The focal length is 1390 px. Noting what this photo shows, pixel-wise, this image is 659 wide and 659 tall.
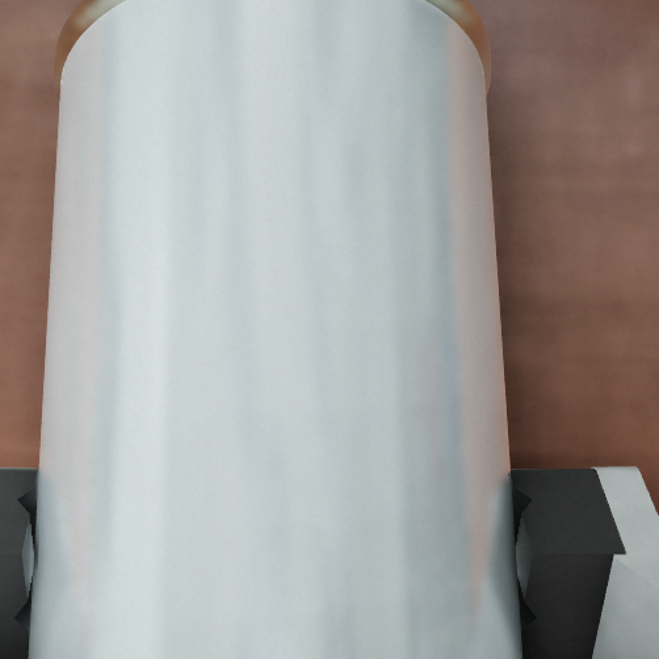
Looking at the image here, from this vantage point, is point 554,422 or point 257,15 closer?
point 257,15

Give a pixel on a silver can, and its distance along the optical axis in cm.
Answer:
(309, 310), 13.4 cm

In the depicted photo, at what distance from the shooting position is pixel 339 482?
0.419 feet

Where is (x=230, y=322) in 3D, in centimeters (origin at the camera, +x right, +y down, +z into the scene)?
(-1.0, -0.1, 13.3)

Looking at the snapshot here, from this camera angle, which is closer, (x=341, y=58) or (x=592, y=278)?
(x=341, y=58)

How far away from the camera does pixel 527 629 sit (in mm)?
147

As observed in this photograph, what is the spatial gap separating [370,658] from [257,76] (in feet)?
0.198

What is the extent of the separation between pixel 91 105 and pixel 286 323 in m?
0.038

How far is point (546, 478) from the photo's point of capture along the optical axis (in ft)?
0.500

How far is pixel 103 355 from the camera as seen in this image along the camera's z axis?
0.453 ft

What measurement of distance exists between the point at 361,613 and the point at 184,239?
4.1 cm

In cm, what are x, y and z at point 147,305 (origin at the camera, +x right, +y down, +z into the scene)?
(-1.8, -0.2, 13.7)

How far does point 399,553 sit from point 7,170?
0.107 metres

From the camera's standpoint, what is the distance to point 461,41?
160 millimetres

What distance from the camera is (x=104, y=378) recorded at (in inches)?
5.39

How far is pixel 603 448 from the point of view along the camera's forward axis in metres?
0.195

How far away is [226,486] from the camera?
127 millimetres
